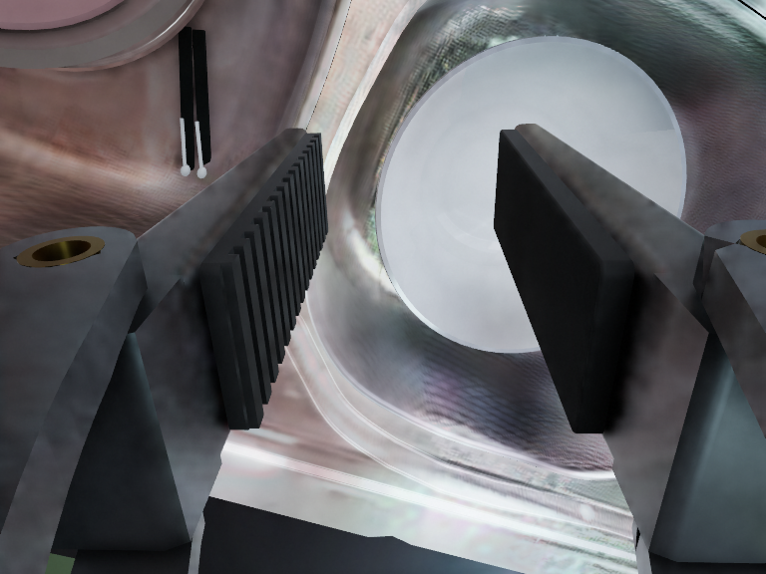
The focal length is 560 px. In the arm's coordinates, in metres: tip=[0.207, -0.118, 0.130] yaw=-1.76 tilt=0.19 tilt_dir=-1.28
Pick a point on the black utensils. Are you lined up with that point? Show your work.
Black utensils: pixel (184, 86)
Where the gripper would land: (353, 118)
Gap right in the image ~ -0.102 m
Gap up in the image ~ 0.012 m
Image right, in the arm's axes = (cos(yaw), sin(yaw)) = (cos(-1.76), sin(-1.76)) = (-0.188, -0.982)
Image up, in the arm's axes = (-sin(yaw), cos(yaw)) = (0.982, -0.188)
Move = gap right * image right + gap up * image up = -0.102 * (-0.188, -0.982) + 0.012 * (0.982, -0.188) = (0.031, 0.098) m
New position = tip + move = (0.207, -0.118) + (0.031, 0.098) = (0.238, -0.020) m
Length of the move = sqrt(0.031**2 + 0.098**2) = 0.103 m
Lined up (within 0.02 m)? 0.103 >= 0.02, so no
